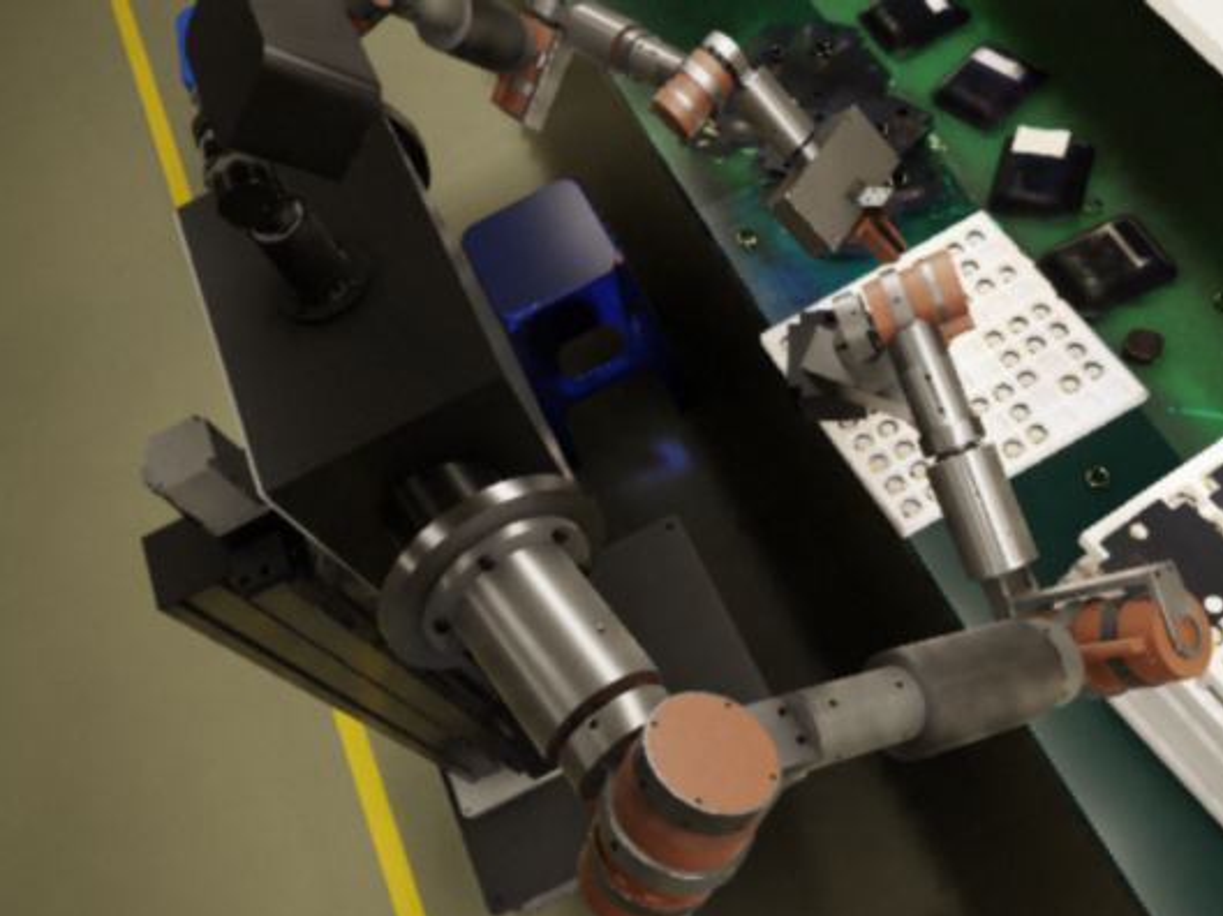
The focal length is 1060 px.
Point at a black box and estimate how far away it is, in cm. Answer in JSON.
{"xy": [990, 91], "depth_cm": 146.9}
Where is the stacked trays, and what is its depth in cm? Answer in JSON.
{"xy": [1196, 732], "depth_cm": 99.7}
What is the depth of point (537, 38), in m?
1.290
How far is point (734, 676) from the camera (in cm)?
163.7
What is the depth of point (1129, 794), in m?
1.108
